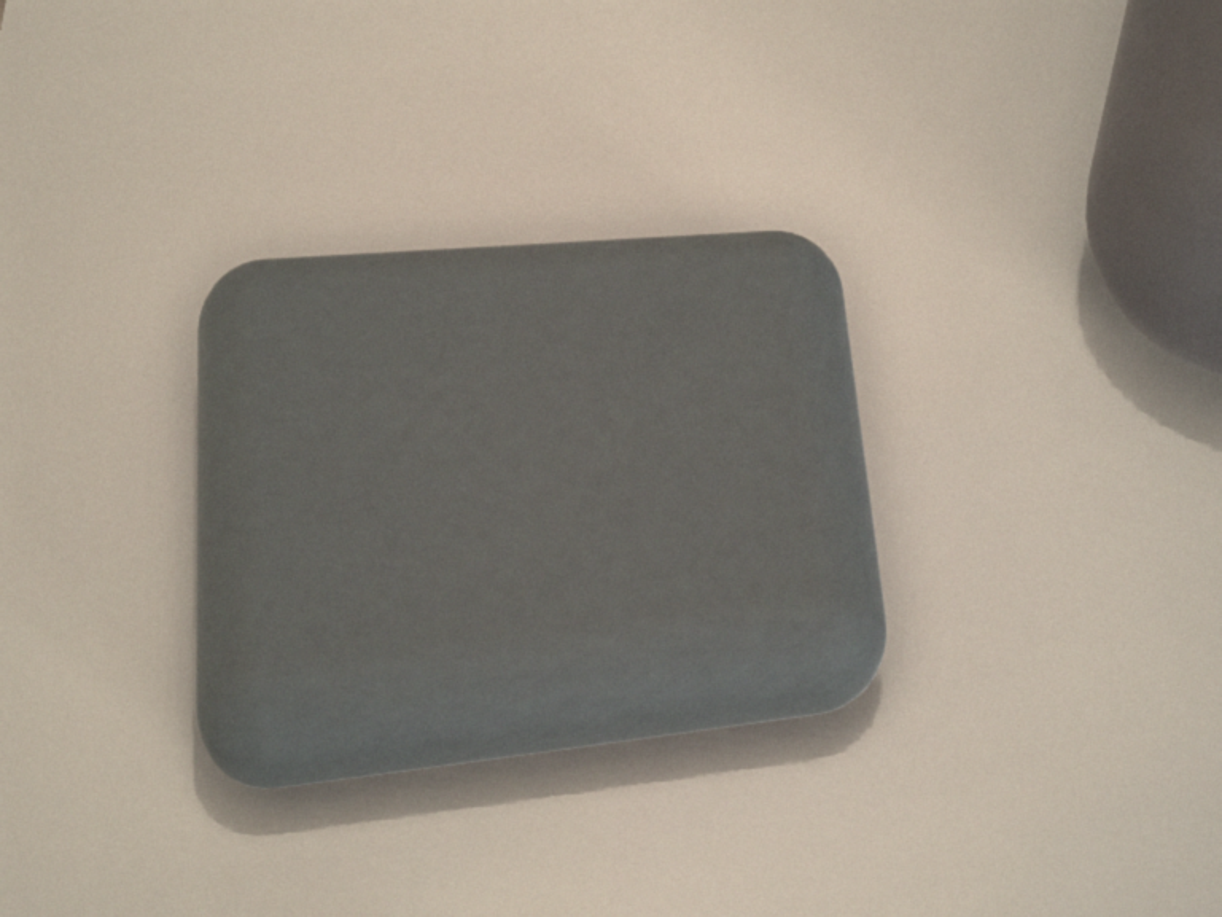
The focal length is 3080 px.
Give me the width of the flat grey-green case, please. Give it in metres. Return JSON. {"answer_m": 0.118}
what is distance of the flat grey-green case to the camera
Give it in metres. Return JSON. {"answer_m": 0.537}
